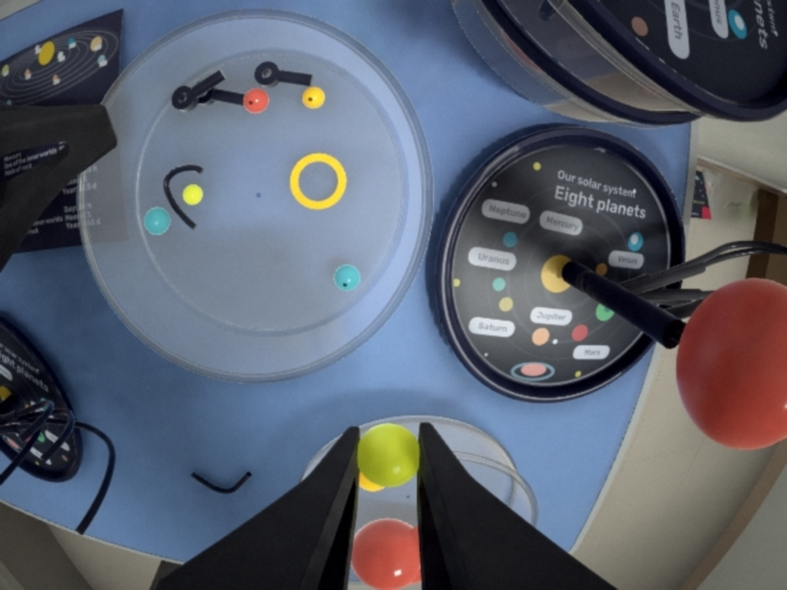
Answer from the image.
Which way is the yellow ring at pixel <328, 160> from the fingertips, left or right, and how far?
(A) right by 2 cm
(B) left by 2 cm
(B) left by 2 cm
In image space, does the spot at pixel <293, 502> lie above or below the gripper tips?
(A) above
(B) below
(B) below
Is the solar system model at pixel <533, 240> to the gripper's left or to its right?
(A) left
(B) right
(B) right
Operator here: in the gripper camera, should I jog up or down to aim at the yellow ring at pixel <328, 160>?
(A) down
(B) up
(B) up
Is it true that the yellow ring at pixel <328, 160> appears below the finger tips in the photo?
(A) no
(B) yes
(A) no
